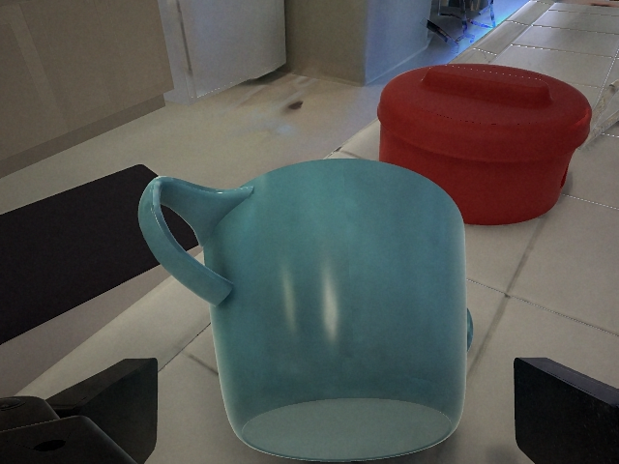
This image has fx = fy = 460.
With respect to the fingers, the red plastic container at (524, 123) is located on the right.
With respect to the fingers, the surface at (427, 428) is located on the right.
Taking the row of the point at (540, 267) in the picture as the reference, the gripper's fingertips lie below it.
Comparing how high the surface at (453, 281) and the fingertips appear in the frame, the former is higher.
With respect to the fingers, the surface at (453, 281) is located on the right.
